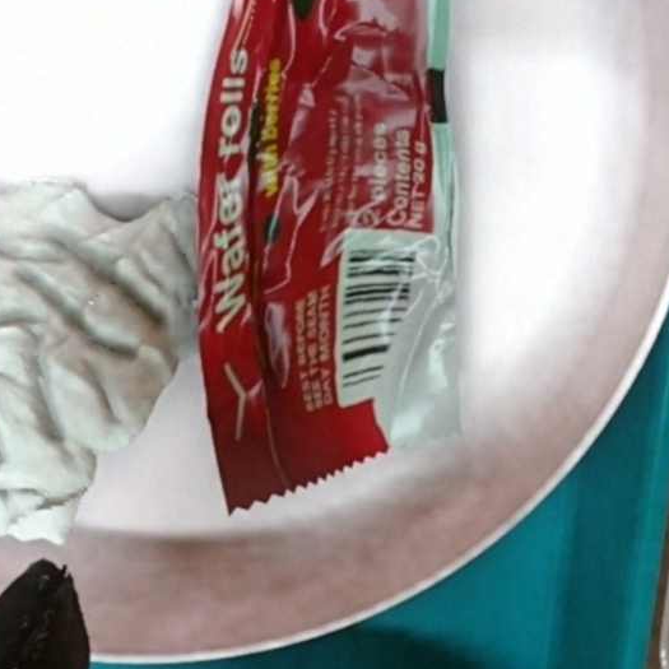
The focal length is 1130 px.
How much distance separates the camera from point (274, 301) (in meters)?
0.193

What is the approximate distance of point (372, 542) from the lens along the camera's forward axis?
0.212 metres

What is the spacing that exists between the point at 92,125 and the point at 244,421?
0.060m

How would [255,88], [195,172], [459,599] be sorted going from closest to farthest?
[255,88] < [195,172] < [459,599]

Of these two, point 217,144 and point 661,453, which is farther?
point 661,453

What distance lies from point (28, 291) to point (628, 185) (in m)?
0.105

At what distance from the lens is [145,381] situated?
18.6 centimetres

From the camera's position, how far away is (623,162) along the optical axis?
7.90 inches

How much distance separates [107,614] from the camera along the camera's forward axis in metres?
0.208

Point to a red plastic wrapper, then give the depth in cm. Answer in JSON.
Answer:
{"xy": [274, 252], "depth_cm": 19.2}

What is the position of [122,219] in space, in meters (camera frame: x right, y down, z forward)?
(-0.038, -0.020, 0.204)

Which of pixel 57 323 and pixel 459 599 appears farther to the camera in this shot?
pixel 459 599

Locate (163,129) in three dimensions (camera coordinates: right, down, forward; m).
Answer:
(-0.030, -0.036, 0.201)

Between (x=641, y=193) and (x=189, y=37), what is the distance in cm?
8.4

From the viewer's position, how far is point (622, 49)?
19.7 cm

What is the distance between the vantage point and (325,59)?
181 millimetres

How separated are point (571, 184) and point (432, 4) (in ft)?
0.148

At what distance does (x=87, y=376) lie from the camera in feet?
0.594
